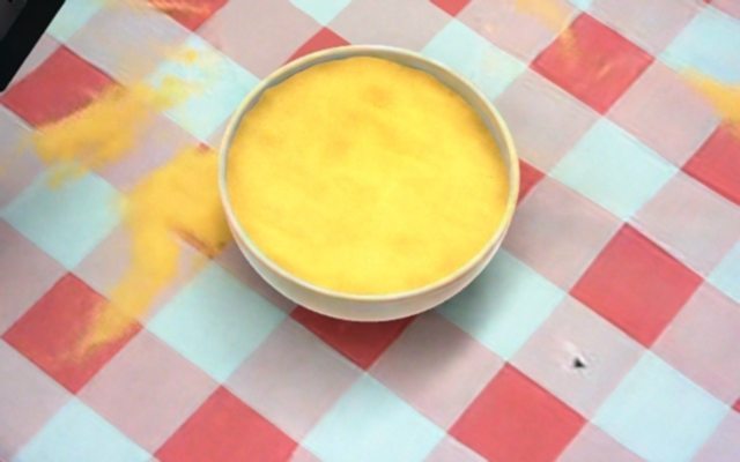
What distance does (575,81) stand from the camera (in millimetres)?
879

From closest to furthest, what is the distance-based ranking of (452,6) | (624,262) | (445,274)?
(445,274), (624,262), (452,6)

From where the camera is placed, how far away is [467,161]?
802mm

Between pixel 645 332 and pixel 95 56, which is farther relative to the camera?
pixel 95 56

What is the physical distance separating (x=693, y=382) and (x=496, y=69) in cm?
16.6

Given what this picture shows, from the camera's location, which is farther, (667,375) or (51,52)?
(51,52)

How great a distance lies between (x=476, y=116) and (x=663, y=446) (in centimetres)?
15.0

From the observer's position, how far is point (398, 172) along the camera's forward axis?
2.621 ft

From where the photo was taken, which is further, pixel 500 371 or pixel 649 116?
pixel 649 116

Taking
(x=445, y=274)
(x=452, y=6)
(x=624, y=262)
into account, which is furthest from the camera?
(x=452, y=6)

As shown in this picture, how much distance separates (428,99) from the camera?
0.818 meters

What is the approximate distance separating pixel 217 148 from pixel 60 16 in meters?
0.096

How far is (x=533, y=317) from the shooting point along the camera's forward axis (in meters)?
0.823

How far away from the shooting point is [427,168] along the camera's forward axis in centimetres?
79.9

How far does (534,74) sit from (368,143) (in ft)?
0.360

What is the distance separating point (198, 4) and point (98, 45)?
4.8 cm

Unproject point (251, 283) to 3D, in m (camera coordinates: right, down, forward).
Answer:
(-0.048, 0.021, 0.824)

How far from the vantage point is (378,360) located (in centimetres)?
80.7

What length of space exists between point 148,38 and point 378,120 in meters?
0.131

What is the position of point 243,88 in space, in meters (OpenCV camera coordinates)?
(-0.054, -0.061, 0.872)

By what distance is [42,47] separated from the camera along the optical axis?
87.9 cm

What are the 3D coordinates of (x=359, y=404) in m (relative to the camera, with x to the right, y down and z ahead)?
(-0.004, 0.068, 0.797)

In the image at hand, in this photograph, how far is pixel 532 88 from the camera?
87.7 cm
